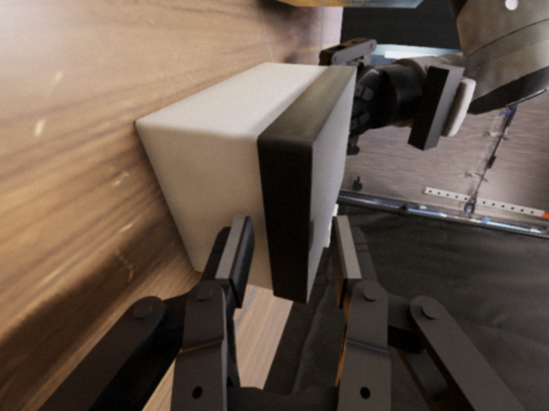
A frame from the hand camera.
Lining my fingers up with the spot at pixel (x=185, y=241) takes a sideways move of 7 cm to the left.
From the fingertips, the distance to the black box lid at pixel (x=305, y=131) comes to 5 cm.
The separation between the fingertips and the spot at pixel (x=253, y=373) measures 36 cm.
